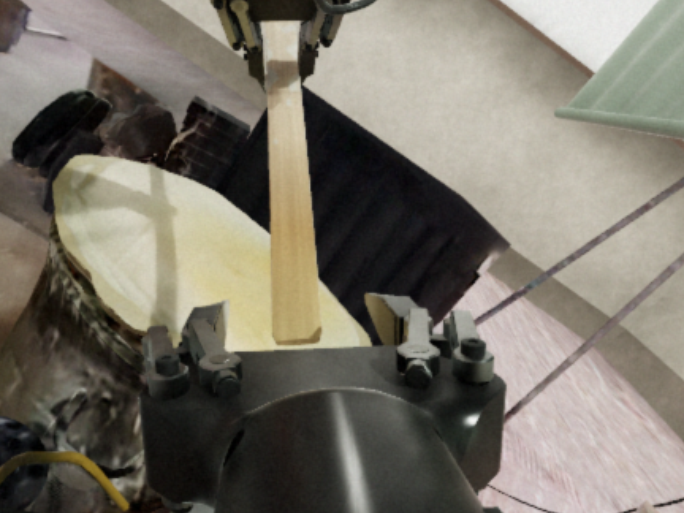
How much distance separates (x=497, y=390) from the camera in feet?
0.395

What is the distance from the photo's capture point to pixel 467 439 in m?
0.110

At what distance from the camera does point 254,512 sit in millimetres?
66

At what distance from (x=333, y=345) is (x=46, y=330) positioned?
317 millimetres

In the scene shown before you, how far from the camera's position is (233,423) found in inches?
3.87

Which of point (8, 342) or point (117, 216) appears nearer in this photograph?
point (117, 216)

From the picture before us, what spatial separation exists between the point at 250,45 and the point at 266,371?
0.264 meters

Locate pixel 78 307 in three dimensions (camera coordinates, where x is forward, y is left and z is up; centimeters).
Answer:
(39.6, 23.6, -4.6)

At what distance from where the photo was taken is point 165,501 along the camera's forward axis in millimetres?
116

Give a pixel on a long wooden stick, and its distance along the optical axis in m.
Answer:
(282, 83), 0.362 m

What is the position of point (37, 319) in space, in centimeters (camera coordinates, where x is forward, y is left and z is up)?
(45.3, 31.6, -6.5)

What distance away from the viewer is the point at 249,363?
0.433ft

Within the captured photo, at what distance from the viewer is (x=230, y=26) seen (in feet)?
0.990

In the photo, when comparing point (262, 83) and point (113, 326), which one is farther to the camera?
point (113, 326)

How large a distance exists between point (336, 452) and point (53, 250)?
444 mm

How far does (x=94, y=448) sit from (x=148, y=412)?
15.88 inches

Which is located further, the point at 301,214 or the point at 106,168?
the point at 106,168

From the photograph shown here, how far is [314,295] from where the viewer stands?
25.1 centimetres
